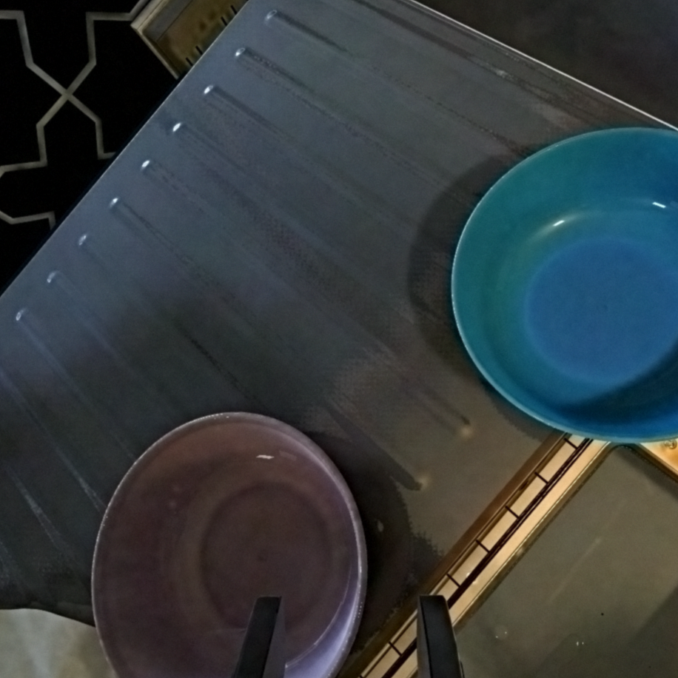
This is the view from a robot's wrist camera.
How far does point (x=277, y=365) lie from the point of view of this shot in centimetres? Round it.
26
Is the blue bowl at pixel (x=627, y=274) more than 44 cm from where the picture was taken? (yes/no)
no
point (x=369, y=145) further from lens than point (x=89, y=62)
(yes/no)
no
